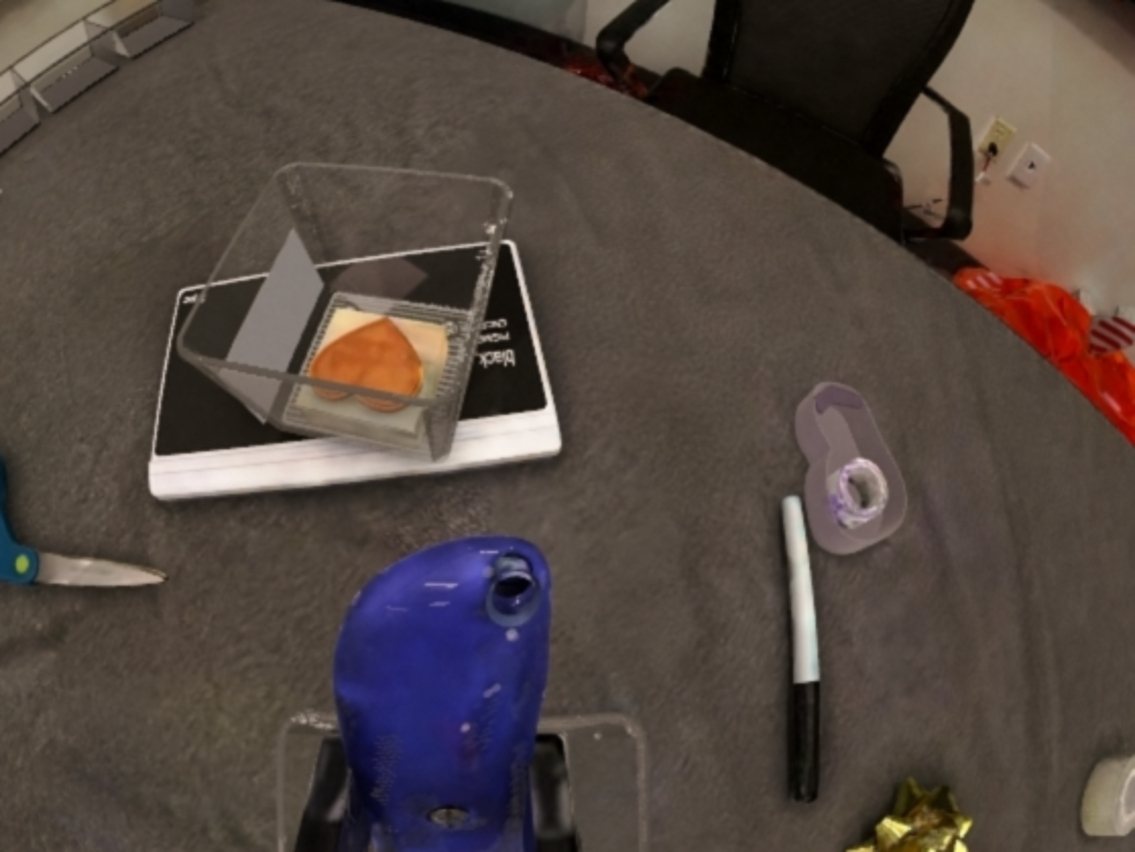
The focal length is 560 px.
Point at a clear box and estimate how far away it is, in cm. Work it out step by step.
Pixel: (318, 240)
Opposite edges: (305, 434), (370, 167)
Span in pixels = √((370 − 305)² + (434 − 167)²) = 275 px
Actual span ≈ 11.1 cm
Distance = focal length × actual span / span in pixels = 560 × 11.1 / 275 = 22.6 cm
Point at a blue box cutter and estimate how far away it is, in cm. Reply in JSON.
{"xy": [446, 783], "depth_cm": 7.3}
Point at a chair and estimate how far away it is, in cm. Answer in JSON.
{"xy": [871, 39], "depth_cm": 67.7}
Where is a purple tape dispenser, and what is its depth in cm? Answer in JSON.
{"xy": [853, 466], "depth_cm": 22.1}
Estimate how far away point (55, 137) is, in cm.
42.4
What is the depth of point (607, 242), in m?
0.318
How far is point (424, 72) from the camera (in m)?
0.424
